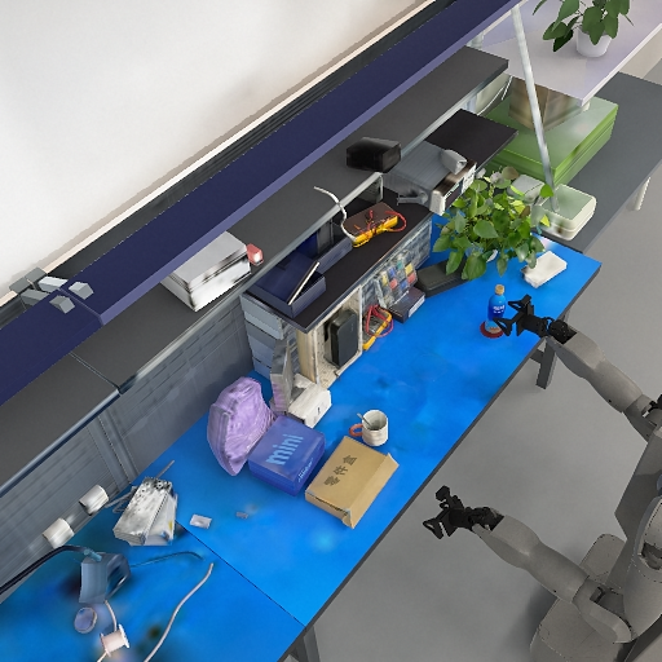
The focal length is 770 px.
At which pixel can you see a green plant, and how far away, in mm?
(507, 230), 2809 mm

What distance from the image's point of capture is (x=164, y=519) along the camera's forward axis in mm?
2261

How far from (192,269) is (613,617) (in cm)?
142.2

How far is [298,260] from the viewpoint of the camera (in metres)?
2.23

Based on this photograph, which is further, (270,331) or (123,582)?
(270,331)

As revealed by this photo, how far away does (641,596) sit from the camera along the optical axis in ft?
6.19

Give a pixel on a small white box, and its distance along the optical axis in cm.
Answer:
(304, 414), 246.0 cm

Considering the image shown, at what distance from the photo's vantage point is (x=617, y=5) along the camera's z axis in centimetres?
274.3

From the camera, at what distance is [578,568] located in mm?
2126

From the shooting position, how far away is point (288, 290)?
7.241 ft

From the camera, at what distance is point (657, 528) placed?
1.75 meters

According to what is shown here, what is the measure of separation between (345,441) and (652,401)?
96.7cm

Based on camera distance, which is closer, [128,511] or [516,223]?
[128,511]

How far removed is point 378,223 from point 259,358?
62.1cm

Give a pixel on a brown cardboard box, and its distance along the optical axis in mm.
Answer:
[340, 489], 2307 mm

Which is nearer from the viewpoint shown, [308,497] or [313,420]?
[308,497]

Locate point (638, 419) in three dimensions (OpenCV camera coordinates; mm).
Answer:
(953, 275, 2388)

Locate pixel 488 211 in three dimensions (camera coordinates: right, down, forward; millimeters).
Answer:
(587, -447, 2873)

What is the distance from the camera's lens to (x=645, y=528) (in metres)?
1.77

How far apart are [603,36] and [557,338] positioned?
120.4 cm
